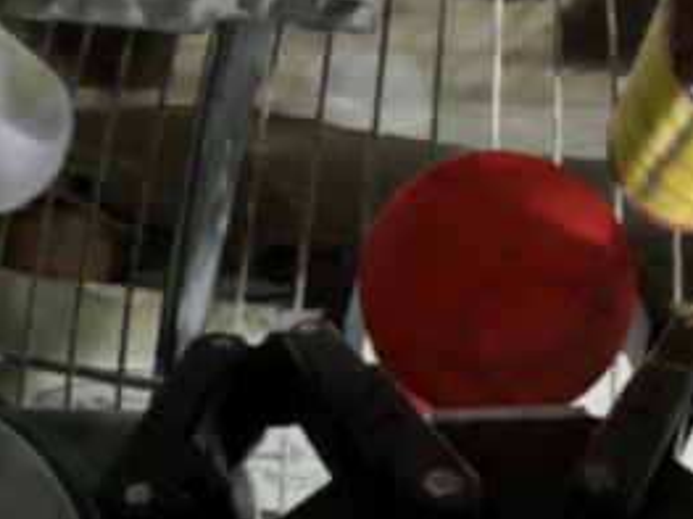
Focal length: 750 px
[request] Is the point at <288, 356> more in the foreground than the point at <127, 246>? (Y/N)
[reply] Y
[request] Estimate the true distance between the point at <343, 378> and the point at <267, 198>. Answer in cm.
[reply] roughly 99.5 cm
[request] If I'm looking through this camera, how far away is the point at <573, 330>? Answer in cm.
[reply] roughly 15.8 cm
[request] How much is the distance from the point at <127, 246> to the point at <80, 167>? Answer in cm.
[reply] roughly 47.6 cm
